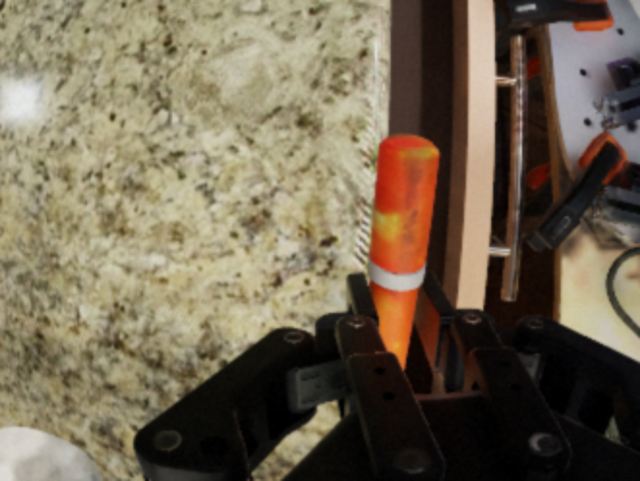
### Along the optical axis, what's the offset from the spot at (420, 223) to the spot at (24, 234)?
A: 0.278 metres
B: 0.152 metres
B: 0.152 metres

### Is the separation between the spot at (470, 118) and the camera under 0.6 metres?
A: No
B: Yes
B: Yes

### Distance between the spot at (283, 246) and the spot at (24, 234) please
A: 0.330 metres
B: 0.204 metres
B: 0.204 metres

### hey which is further back, the spot at (64, 416) or the spot at (534, 325)
A: the spot at (64, 416)
B: the spot at (534, 325)
A: the spot at (64, 416)

### What's the camera's distance to the spot at (283, 246)?
A: 0.255 metres
B: 0.124 metres
A: 0.255 metres

### How long would a straight line from the spot at (534, 325) to the spot at (470, 118) be?
A: 0.092 metres
B: 0.375 metres
C: 0.186 metres
D: 0.046 metres
C: 0.186 metres

### Estimate the distance from the camera to the spot at (24, 103).
A: 0.283 metres
B: 0.540 metres
C: 1.033 metres
A: 0.283 metres

